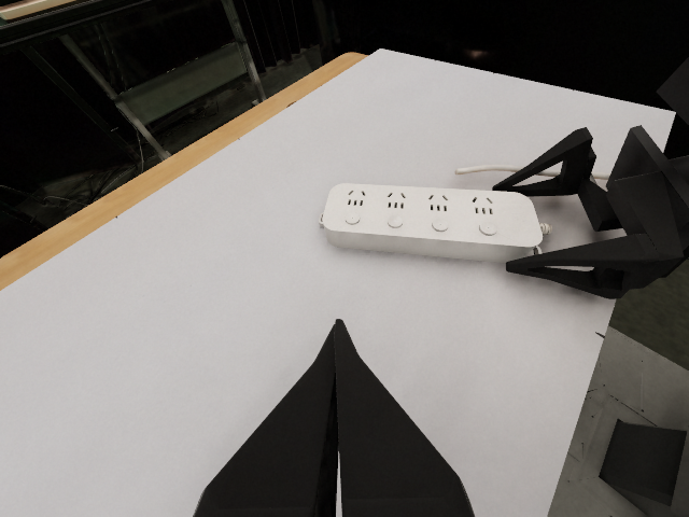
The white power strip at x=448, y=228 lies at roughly 22 centimetres from the camera.
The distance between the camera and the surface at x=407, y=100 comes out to 39 centimetres.
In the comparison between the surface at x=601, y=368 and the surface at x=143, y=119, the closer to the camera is the surface at x=601, y=368.
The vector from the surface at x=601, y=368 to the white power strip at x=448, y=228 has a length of 61 centimetres.
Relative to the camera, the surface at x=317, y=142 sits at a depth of 35 centimetres.
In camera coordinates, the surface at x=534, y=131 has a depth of 32 centimetres.
